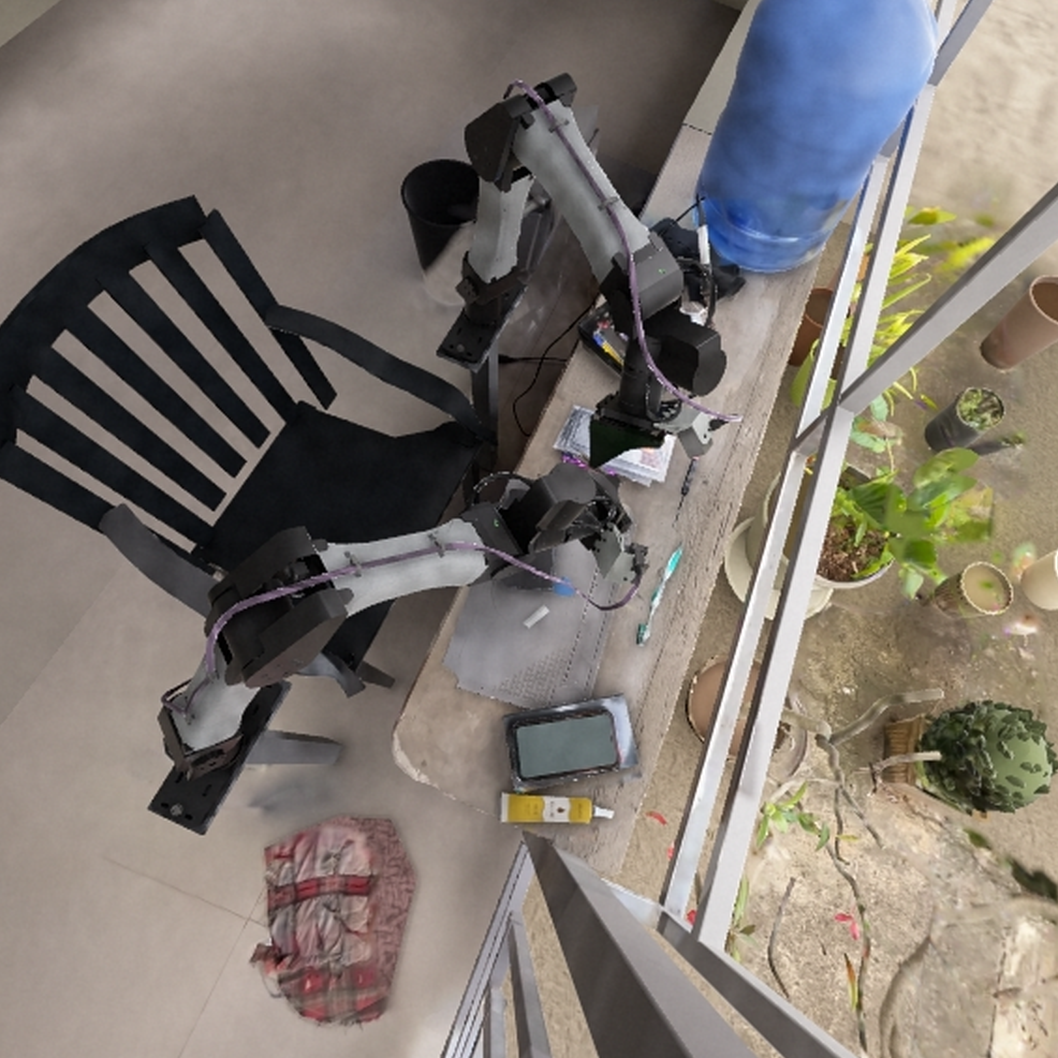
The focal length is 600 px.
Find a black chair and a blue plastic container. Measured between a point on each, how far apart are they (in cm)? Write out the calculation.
Black chair: pixel (315, 455), depth ~ 118.4 cm
Blue plastic container: pixel (796, 75), depth ~ 87.8 cm
Difference across the image ~ 97.6 cm
Depth difference = 118.4 - 87.8 = 30.6 cm
Straight-line distance = sqrt(difference across the image**2 + depth difference**2) = sqrt(97.6**2 + 30.6**2) = 102.3 cm
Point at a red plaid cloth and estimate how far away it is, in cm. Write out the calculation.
Location: (343, 952)
Edge pixels: (268, 910), (404, 928)
Size in pixels = sqrt((404 - 268)**2 + (928 - 910)**2) = 137 px
Physical size ~ 28.0 cm
Distance from the camera = focal length * physical size / size in pixels = 600 * 28.0 / 137 = 122.6 cm
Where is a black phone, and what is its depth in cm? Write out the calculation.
Location: (562, 734)
Edge pixels: (513, 753), (617, 737)
Size in pixels = sqrt((617 - 513)**2 + (753 - 737)**2) = 105 px
Physical size ~ 14.7 cm
Distance from the camera = focal length * physical size / size in pixels = 600 * 14.7 / 105 = 84.0 cm
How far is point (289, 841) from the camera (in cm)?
126.8
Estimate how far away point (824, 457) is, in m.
0.743
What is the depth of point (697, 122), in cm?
133.4
